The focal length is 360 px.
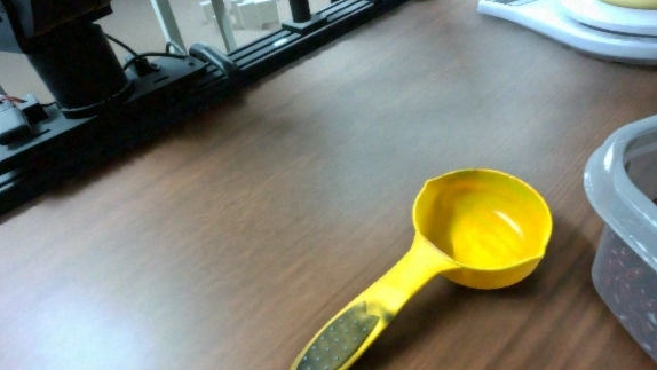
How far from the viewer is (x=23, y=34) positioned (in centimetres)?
24.1

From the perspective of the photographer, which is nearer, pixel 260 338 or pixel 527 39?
pixel 260 338

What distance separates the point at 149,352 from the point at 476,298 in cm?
17.4

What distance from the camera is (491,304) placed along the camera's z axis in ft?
0.628

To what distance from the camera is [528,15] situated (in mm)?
378

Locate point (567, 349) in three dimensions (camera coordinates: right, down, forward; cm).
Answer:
(10.6, 7.3, 17.3)

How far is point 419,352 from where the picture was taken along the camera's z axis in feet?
0.587

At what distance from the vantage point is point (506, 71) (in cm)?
34.7

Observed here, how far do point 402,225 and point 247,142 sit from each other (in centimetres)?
15.8

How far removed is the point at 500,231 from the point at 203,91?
0.970 ft

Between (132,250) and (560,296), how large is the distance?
0.839 feet

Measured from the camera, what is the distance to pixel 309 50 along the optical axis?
1.417 feet

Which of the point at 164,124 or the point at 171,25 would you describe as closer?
the point at 164,124

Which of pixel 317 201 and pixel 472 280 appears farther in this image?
pixel 317 201

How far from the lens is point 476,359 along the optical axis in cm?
17.4

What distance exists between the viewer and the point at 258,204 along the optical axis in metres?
0.261

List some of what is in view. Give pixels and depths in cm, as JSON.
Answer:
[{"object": "yellow scoop", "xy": [459, 207], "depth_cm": 22.8}, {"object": "white scale", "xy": [570, 14], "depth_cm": 34.2}]

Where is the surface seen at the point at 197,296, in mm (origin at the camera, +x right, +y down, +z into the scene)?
(-77, 65, 214)
